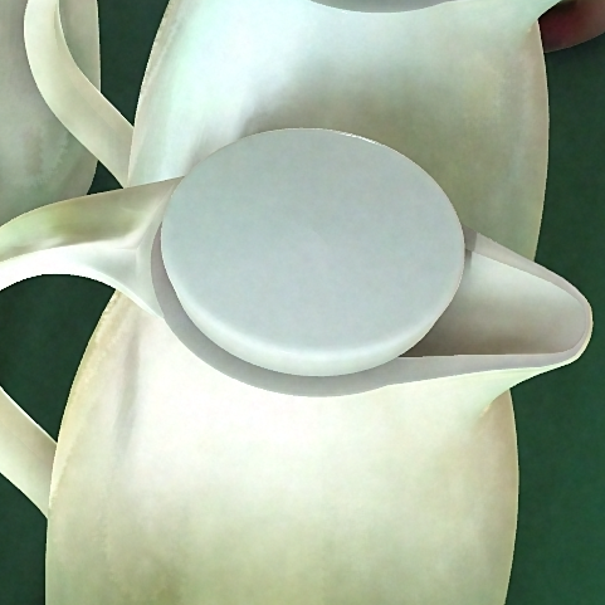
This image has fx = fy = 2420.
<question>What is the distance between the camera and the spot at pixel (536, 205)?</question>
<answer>83.7 centimetres</answer>
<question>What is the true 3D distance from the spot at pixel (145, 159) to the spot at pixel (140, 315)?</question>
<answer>16.4 centimetres</answer>
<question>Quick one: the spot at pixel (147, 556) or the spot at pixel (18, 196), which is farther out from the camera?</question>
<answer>The spot at pixel (18, 196)</answer>
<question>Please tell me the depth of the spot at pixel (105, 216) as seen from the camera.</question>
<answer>69.1 centimetres</answer>
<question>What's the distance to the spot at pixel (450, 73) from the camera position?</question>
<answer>76.3 centimetres</answer>
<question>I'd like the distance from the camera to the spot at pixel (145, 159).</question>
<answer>82.7 centimetres</answer>
